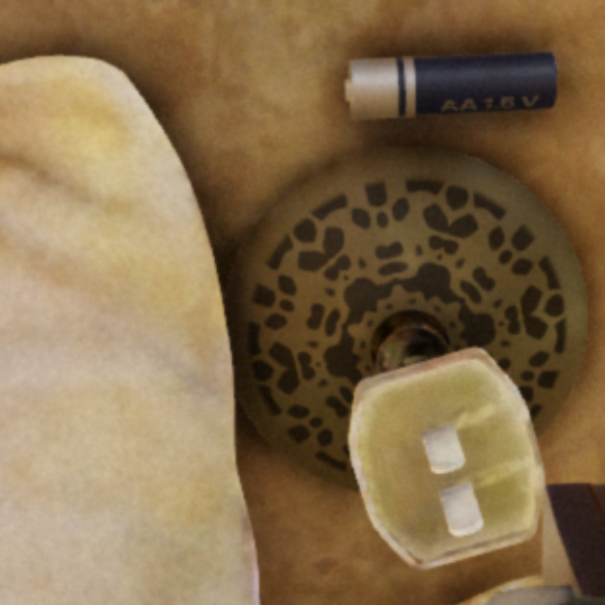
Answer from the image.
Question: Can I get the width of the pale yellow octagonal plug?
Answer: 0.034 m.

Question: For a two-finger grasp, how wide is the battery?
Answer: 0.013 m.

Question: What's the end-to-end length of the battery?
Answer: 0.050 m.

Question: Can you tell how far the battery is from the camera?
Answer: 0.275 m.

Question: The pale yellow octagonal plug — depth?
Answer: 0.218 m.

